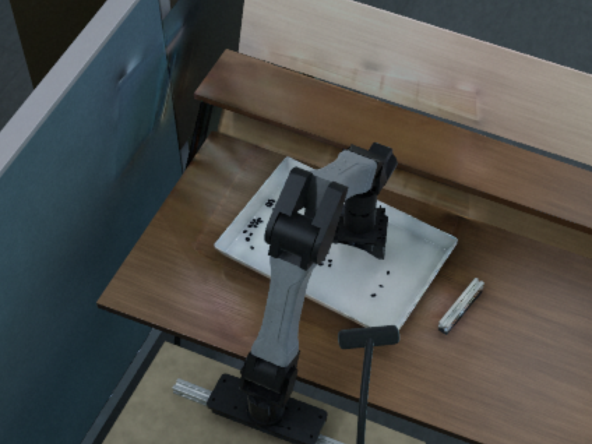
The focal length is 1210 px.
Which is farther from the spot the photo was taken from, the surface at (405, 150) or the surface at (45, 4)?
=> the surface at (45, 4)
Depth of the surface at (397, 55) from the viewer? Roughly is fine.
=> 8ft
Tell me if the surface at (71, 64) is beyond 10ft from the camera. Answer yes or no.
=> no
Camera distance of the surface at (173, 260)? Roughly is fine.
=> 7ft
